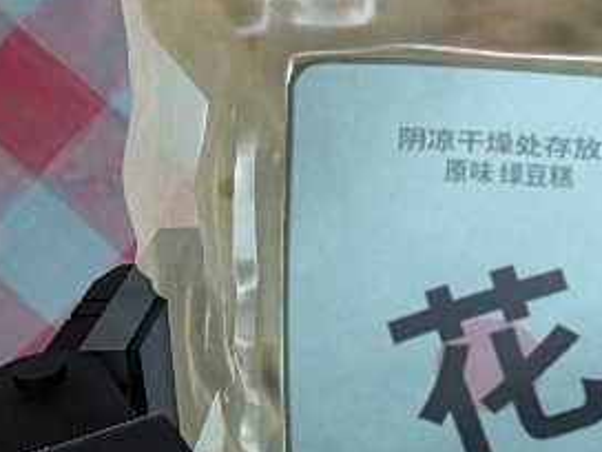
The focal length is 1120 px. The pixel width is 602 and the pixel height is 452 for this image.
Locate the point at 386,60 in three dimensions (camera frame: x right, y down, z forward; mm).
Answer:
(8, -16, 110)

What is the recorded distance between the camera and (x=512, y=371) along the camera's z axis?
0.385 ft

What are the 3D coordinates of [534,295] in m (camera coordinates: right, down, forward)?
(0.024, 0.007, 0.114)

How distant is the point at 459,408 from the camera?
0.119m

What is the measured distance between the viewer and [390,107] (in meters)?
0.111

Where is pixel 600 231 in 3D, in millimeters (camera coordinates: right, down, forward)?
(31, 1, 111)

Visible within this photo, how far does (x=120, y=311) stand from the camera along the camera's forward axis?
13.1 centimetres

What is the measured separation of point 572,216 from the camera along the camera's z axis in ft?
0.366

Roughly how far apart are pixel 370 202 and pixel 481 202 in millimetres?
11

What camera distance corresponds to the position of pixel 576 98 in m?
0.108

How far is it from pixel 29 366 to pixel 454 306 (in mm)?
43

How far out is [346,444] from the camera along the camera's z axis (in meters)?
0.123

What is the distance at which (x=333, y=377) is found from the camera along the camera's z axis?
120 mm

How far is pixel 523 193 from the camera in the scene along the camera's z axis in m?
0.112
